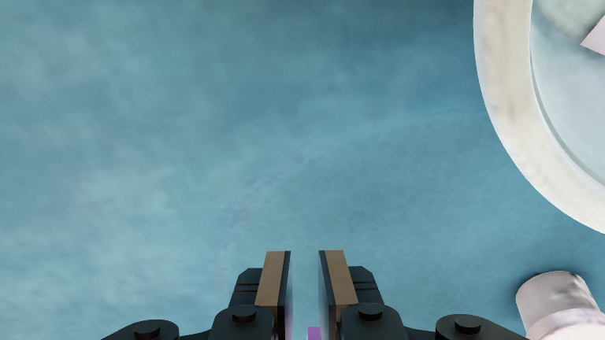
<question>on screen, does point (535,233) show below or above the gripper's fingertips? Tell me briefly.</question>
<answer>Point (535,233) appears above the gripper's fingertips in the picture.</answer>
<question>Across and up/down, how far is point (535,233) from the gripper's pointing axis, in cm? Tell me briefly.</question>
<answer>The gripper should go 15.1 cm right and 5.3 cm down.</answer>
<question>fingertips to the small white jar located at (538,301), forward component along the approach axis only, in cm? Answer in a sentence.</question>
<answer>The remaining forward travel before the fingers are even with the small white jar located at (538,301) is 20.6 cm.</answer>
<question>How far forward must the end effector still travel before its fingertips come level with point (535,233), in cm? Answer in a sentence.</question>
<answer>Projected onto the approach axis, the distance from the fingertips to point (535,233) comes to 20.4 cm.</answer>
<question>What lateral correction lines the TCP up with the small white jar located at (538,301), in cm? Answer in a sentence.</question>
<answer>The left/right displacement of the small white jar located at (538,301) relative to the tool tip is 15.8 cm right.</answer>
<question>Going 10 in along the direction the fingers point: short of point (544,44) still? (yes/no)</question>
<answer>No.</answer>
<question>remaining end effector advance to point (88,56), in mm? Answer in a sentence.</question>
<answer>In the gripper's forward direction, the gap from the tips to point (88,56) measures 142 mm.</answer>
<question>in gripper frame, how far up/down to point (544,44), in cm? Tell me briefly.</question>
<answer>It's 6.6 cm up in the gripper's frame.</answer>
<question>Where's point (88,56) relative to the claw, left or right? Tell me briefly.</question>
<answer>Point (88,56) is positioned to the gripper's left.</answer>
